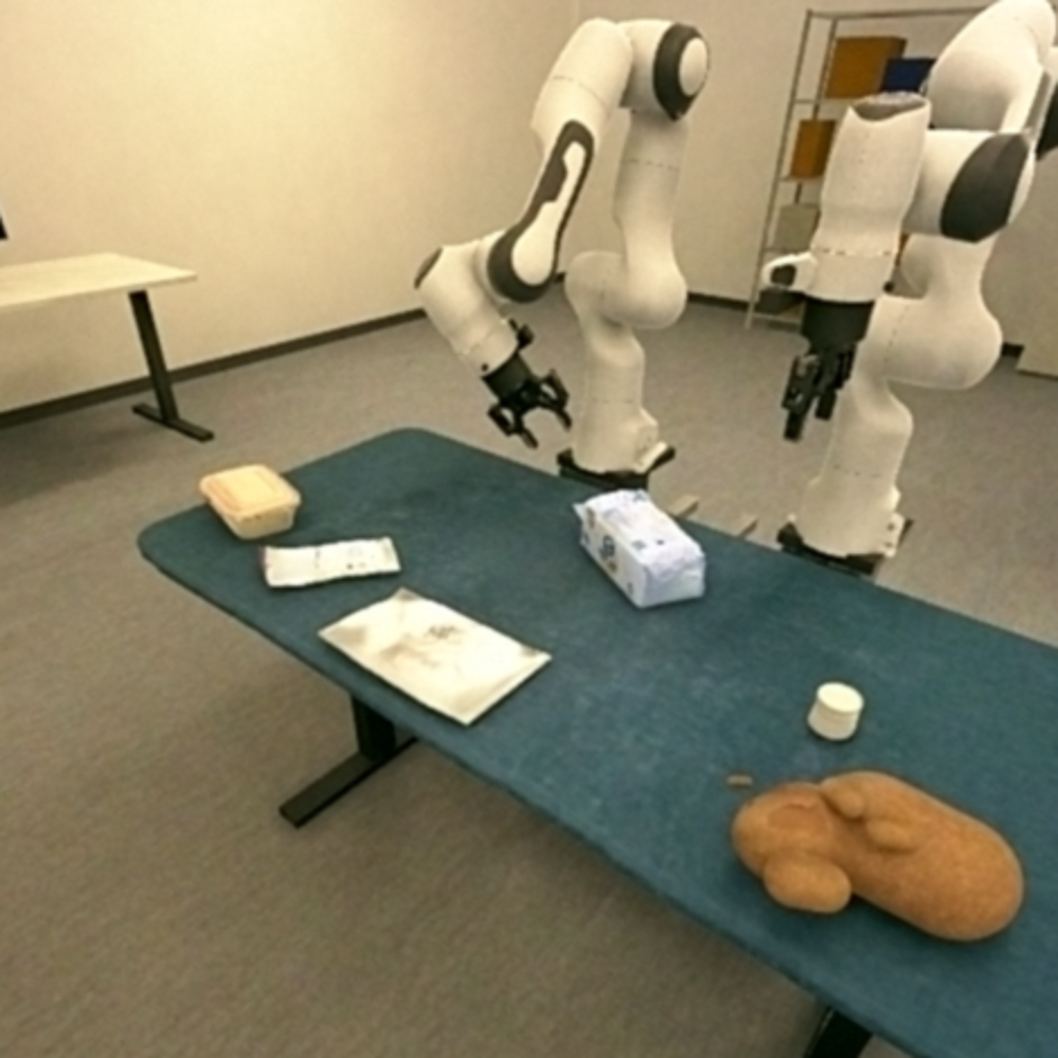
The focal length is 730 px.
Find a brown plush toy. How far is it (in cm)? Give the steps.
Position in the image: (957, 894)
Endpoints: (869, 900), (893, 777)
Size in pixels = sqrt((893 - 869)**2 + (900 - 777)**2) = 125 px
Real size ~ 11.8 cm
Depth = focal length * real size / size in pixels = 730 * 11.8 / 125 = 68.9 cm
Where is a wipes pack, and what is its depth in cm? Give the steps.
Position in the image: (626, 543)
Endpoints: (593, 499), (692, 598)
Size in pixels = sqrt((692 - 593)**2 + (598 - 499)**2) = 140 px
Real size ~ 23.7 cm
Depth = focal length * real size / size in pixels = 730 * 23.7 / 140 = 123.6 cm
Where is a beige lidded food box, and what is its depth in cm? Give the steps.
Position in the image: (259, 487)
Endpoints: (211, 501), (285, 482)
Size in pixels = sqrt((285 - 211)**2 + (501 - 482)**2) = 76 px
Real size ~ 13.6 cm
Depth = focal length * real size / size in pixels = 730 * 13.6 / 76 = 130.6 cm
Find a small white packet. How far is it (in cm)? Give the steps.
Position in the image: (311, 563)
Endpoints: (261, 567), (396, 557)
Size in pixels = sqrt((396 - 261)**2 + (567 - 557)**2) = 135 px
Real size ~ 21.6 cm
Depth = focal length * real size / size in pixels = 730 * 21.6 / 135 = 116.8 cm
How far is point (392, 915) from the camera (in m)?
1.529
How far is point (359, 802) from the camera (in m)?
1.771
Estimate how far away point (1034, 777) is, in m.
0.860
